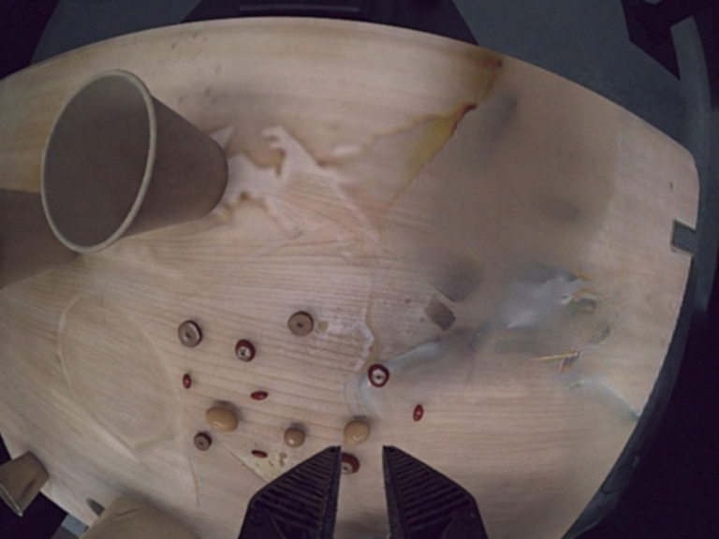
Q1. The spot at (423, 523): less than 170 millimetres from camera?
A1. Yes.

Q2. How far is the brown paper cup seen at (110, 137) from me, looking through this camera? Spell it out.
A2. One hundred seventeen millimetres.

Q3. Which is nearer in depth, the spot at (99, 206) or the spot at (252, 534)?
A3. The spot at (252, 534).

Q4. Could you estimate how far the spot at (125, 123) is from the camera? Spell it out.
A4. One hundred nineteen millimetres.

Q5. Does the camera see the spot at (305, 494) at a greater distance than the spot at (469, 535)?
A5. Yes.

